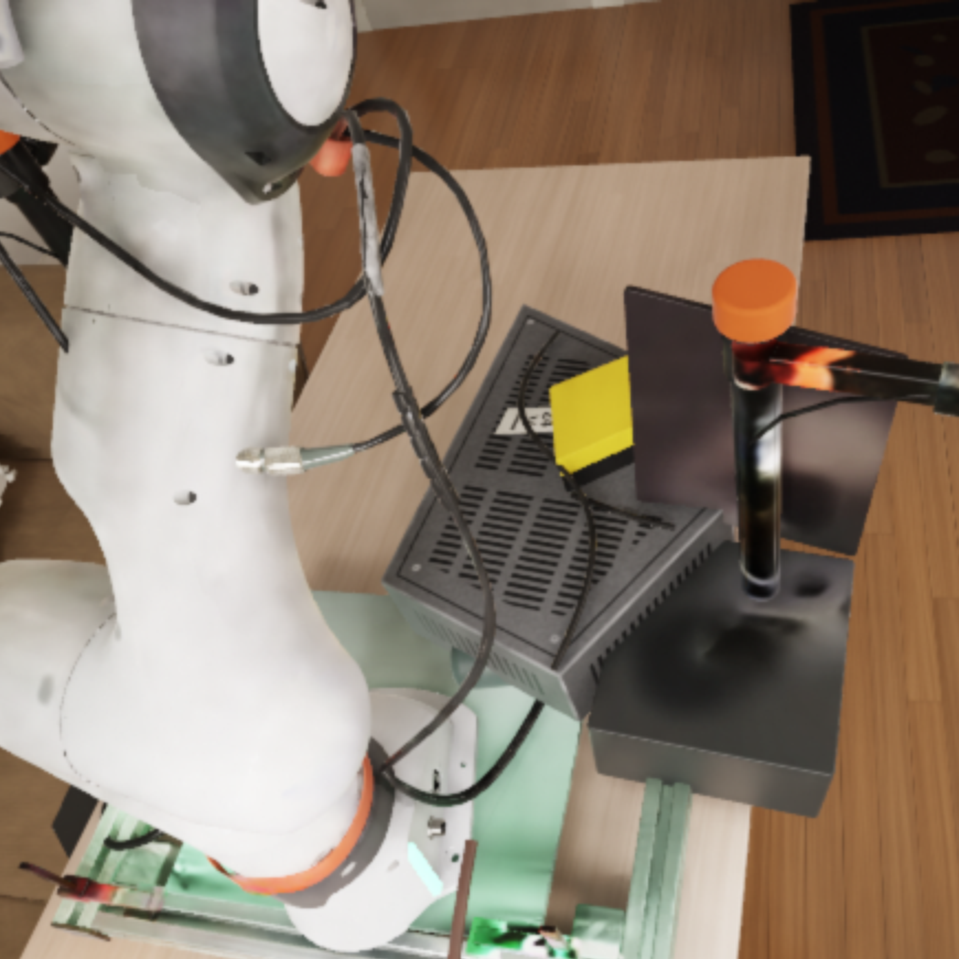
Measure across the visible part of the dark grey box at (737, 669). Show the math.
Actual size ≈ 18.3 cm
Edge pixels: (617, 645), (842, 690)
Size in the image = √((842 − 617)² + (690 − 645)²) = 229 px
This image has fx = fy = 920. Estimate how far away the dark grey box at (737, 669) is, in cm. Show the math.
Distance from the camera = focal length × actual size / size in the image = 920 × 18.3 / 229 = 73.5 cm
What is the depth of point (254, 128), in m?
0.345
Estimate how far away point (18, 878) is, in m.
1.156
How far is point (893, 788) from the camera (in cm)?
148.9
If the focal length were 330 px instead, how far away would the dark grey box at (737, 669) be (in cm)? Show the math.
Distance from the camera = focal length × actual size / size in the image = 330 × 18.3 / 229 = 26.4 cm
